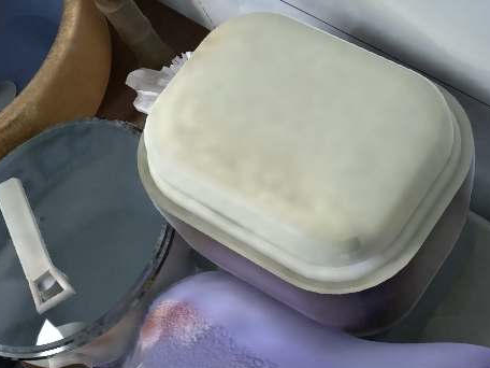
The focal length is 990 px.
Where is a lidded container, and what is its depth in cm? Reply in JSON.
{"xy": [311, 224], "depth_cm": 81.8}
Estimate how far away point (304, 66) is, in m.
0.887
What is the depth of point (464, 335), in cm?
103.9
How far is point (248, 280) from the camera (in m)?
0.968
